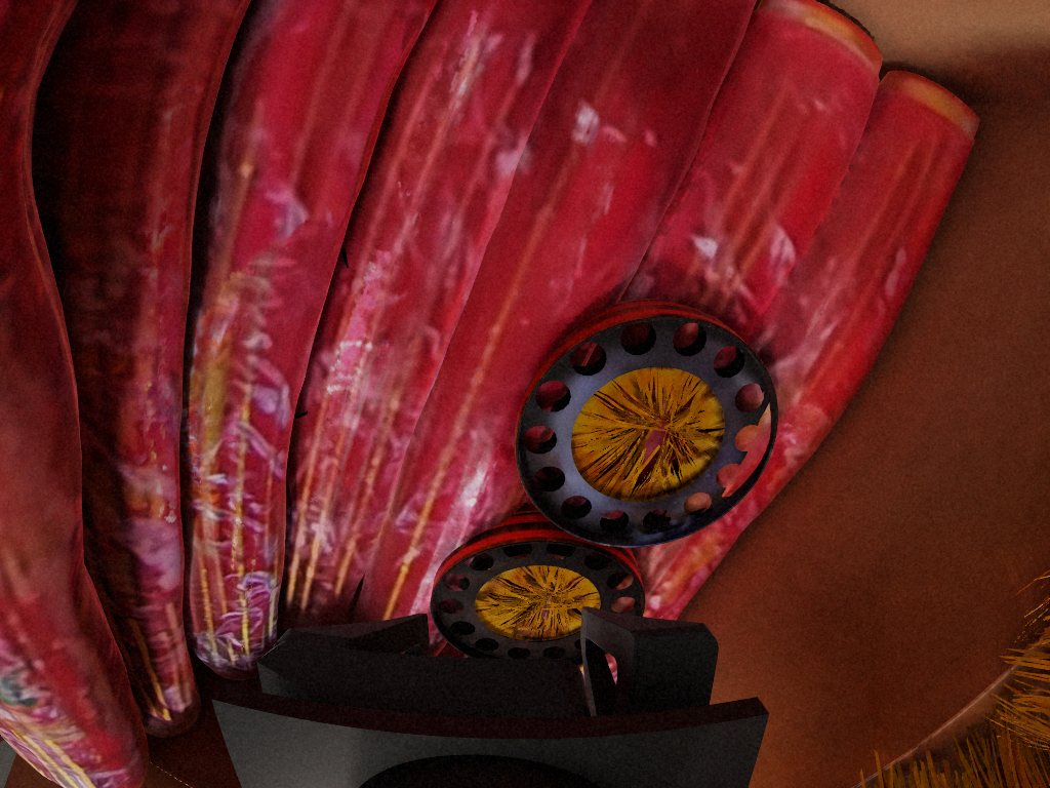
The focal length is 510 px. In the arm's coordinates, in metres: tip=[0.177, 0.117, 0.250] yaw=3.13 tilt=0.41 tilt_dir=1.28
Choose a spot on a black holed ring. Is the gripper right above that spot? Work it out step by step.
Black holed ring: at (532, 415)
Where the gripper would land: (543, 428)
Gap right in the picture ≈ -0.005 m
Gap up in the picture ≈ 0.016 m
Picture right, in the arm's axes = (cos(yaw), sin(yaw)) = (cos(3.13), sin(3.13)) = (-1.000, 0.012)
Picture up, in the arm's axes = (-sin(yaw), cos(yaw)) = (-0.012, -1.000)
Move = gap right × picture right + gap up × picture up = -0.005 × (-1.000, 0.012) + 0.016 × (-0.012, -1.000) = (0.005, -0.016) m
New position = tip + move = (0.177, 0.117) + (0.005, -0.016) = (0.182, 0.101) m
Distance to move = √(0.005² + (-0.016)²) = 0.017 m
Lined up (within 0.02 m)? 0.017 < 0.02, so yes
